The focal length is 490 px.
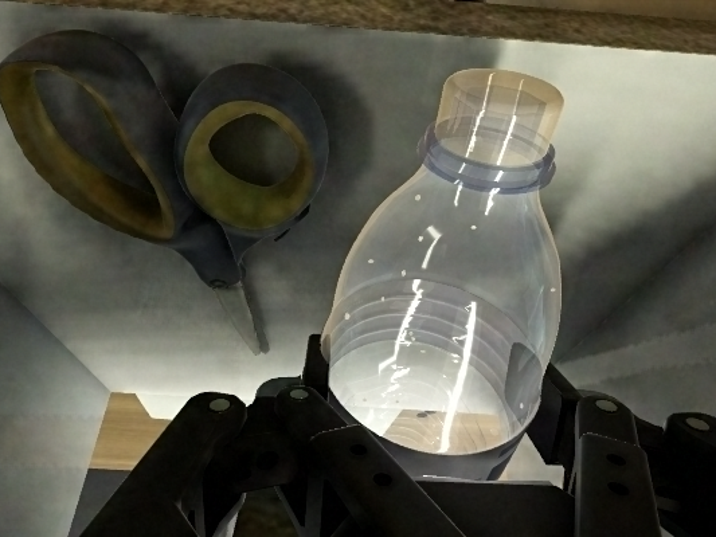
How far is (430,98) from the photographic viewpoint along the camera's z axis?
135 millimetres

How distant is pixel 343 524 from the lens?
8.9 cm

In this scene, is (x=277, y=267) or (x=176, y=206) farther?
(x=277, y=267)

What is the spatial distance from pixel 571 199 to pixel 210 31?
12.4cm

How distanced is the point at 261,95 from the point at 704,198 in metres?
0.15

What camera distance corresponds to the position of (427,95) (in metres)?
0.13

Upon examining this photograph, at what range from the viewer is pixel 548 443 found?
13.8cm

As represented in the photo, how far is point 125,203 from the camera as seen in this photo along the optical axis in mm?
156

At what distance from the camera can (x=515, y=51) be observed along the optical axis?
0.12 m

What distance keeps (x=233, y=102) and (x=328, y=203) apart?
0.06 m

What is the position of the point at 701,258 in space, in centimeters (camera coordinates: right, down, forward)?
(12.4, -0.4, 18.3)

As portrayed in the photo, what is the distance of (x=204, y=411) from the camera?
110 millimetres

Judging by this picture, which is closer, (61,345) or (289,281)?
(289,281)

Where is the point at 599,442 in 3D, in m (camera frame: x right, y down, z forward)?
(0.048, 0.035, 0.100)

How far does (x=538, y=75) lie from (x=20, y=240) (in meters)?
0.20

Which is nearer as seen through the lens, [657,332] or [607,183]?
[607,183]

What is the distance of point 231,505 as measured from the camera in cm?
11.3
